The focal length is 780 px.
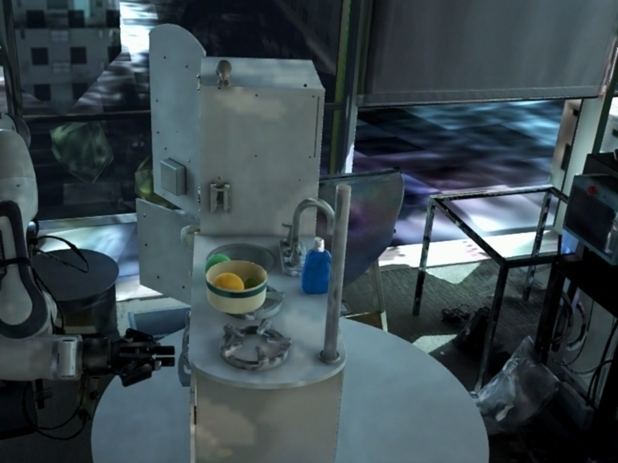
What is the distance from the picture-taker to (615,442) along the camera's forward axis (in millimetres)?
2852

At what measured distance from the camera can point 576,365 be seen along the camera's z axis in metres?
3.016

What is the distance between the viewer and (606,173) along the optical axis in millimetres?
2707

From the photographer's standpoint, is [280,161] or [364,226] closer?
[280,161]

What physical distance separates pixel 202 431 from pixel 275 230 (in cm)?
55.9

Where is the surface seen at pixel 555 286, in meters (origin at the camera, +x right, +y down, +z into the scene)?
(0.927, 0.207, 2.932)

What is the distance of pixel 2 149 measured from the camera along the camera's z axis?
1508 millimetres

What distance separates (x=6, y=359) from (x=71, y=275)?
76.83 inches

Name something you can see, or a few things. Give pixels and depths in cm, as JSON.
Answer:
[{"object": "cream pot", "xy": [233, 297], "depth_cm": 153.1}]

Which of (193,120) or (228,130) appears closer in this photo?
(228,130)

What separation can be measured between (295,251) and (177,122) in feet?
2.012

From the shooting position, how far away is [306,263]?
1.665 metres

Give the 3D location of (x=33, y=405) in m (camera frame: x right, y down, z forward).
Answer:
(-0.666, 0.421, 1.886)

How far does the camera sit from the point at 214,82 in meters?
1.769

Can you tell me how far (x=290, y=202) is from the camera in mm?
1893

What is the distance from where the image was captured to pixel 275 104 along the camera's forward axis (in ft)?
5.837

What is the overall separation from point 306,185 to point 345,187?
1.818 feet

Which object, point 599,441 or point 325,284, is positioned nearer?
point 325,284
